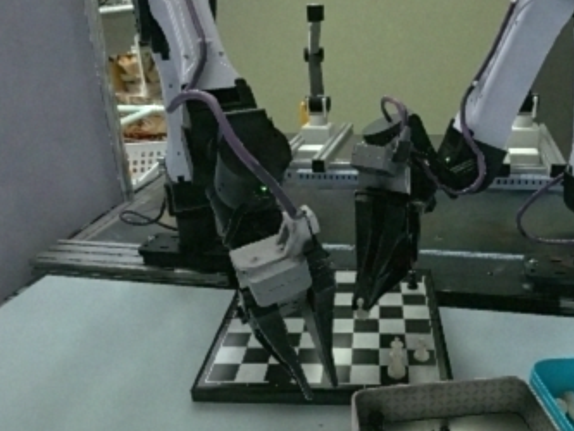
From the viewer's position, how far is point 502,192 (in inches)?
44.84

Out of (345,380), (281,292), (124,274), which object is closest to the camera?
(281,292)

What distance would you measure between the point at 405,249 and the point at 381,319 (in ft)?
0.415

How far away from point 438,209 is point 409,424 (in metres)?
0.612

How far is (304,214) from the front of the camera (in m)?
0.393

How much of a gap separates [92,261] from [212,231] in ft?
0.778

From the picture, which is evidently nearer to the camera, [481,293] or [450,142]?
[450,142]

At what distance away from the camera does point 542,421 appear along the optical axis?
19.00 inches

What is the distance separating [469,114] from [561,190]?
590 millimetres

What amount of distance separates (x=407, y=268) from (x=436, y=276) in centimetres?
20.8

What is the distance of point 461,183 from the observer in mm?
640

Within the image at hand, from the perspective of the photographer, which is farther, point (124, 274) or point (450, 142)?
point (124, 274)

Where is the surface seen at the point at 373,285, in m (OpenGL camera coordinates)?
(0.093, -0.075, -0.582)

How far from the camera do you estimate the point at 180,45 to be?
1.841 ft

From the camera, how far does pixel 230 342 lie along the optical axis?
0.673 m

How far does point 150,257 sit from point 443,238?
499mm

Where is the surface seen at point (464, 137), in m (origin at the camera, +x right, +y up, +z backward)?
(0.208, 0.091, -0.633)

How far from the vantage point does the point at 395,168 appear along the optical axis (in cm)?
57.9

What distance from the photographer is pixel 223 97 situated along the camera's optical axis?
52.9 cm

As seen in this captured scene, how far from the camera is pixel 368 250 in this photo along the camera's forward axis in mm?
595

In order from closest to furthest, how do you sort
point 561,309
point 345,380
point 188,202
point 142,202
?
point 345,380, point 561,309, point 188,202, point 142,202

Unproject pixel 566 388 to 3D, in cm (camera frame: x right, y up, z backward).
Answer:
(28.5, -17.6, -53.6)

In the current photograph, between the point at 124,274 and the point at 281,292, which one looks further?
the point at 124,274
